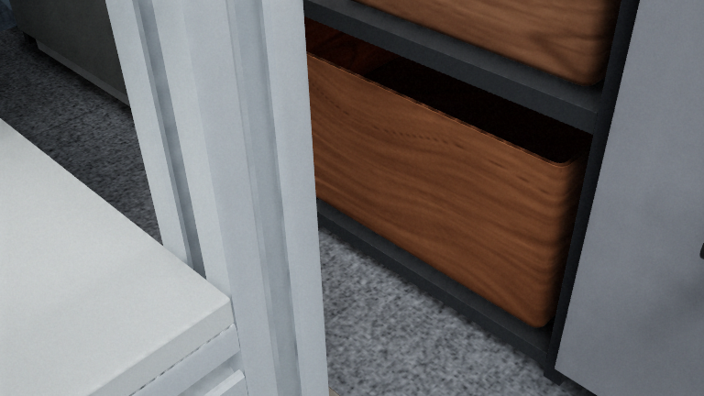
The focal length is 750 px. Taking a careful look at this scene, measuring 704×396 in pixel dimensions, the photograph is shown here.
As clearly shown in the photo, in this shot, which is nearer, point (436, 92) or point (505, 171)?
point (505, 171)

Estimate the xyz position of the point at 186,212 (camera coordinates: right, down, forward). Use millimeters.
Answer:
(-55, 5, 249)

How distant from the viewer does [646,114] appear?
30.8 centimetres

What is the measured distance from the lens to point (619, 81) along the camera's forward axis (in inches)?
12.63

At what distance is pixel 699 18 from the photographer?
0.901 ft

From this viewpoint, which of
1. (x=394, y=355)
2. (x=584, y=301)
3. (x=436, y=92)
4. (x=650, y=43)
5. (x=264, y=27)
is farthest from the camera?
(x=436, y=92)

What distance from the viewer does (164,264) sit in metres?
0.251

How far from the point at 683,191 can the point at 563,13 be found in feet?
0.315

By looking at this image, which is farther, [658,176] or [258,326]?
[658,176]

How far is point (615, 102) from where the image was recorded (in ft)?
1.072

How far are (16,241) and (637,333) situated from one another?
0.930 ft

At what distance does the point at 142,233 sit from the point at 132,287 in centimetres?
2.7

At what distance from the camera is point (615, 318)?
37.3cm

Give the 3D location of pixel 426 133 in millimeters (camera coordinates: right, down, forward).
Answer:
(44, -38, 437)

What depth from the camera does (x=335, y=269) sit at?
52.7 cm

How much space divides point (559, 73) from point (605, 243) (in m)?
0.084

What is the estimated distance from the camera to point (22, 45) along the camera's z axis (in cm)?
82.1

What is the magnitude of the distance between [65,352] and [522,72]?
24.7 cm

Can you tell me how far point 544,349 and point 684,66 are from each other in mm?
207

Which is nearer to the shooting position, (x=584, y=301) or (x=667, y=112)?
(x=667, y=112)

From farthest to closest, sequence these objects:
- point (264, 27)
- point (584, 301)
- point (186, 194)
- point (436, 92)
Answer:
point (436, 92)
point (584, 301)
point (186, 194)
point (264, 27)

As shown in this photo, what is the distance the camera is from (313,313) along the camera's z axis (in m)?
0.277

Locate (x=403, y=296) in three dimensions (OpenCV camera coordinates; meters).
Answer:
(0.035, 0.067, 0.504)
